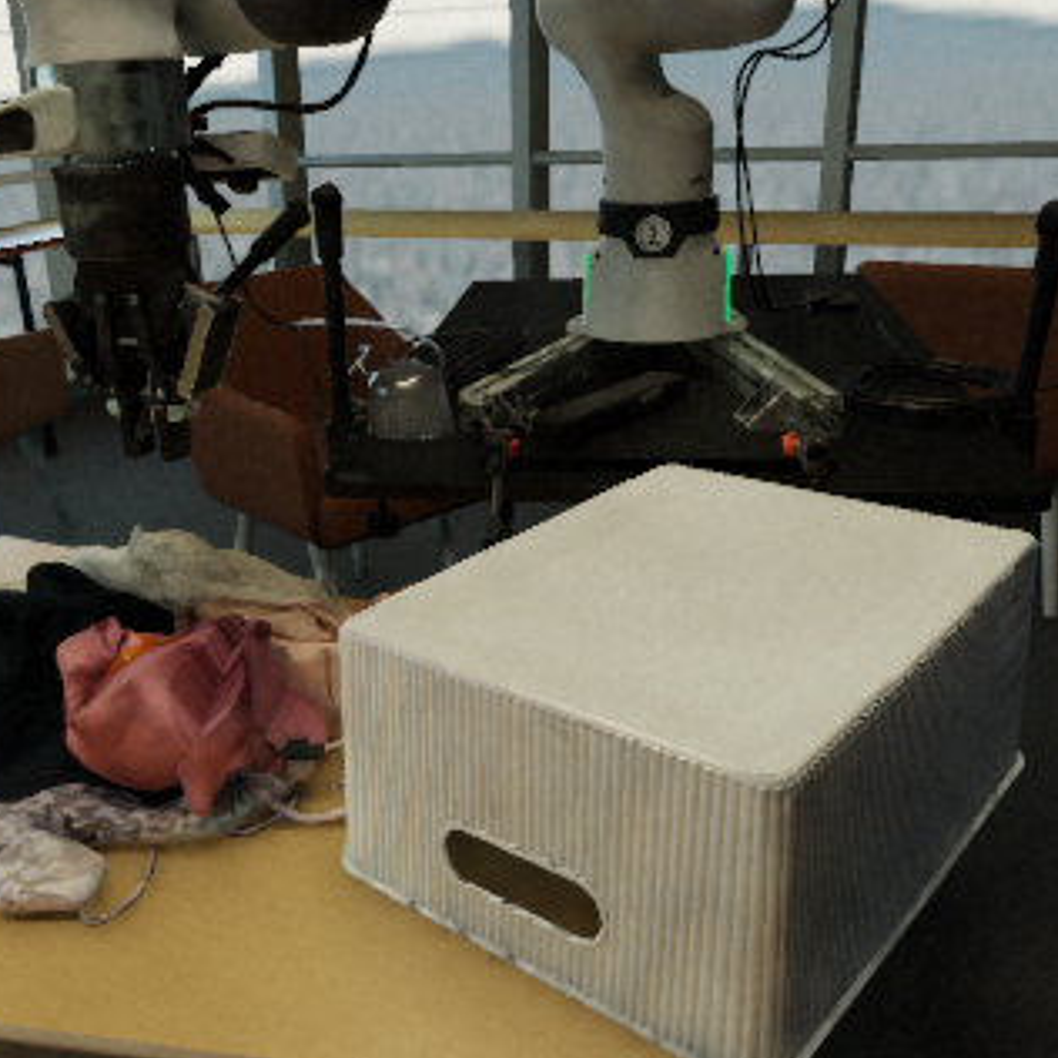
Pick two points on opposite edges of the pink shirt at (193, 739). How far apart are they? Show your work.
Actual span ~ 12.3 cm
Edge pixels: (190, 626), (195, 812)
Span in pixels = sqrt((195 - 190)**2 + (812 - 626)**2) = 186 px
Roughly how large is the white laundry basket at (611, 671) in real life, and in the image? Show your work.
Actual span ~ 34.4 cm
Edge pixels: (445, 569), (960, 854)
Span in pixels = sqrt((960 - 445)**2 + (854 - 569)**2) = 589 px
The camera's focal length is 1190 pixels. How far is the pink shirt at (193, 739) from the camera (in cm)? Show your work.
Distance from the camera = focal length * actual span / span in pixels = 1190 * 12.3 / 186 = 78.7 cm
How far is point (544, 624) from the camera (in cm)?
68.5
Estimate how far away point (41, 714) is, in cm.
81.0
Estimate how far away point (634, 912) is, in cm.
57.8
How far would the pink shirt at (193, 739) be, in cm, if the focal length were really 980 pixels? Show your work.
Distance from the camera = focal length * actual span / span in pixels = 980 * 12.3 / 186 = 64.8 cm
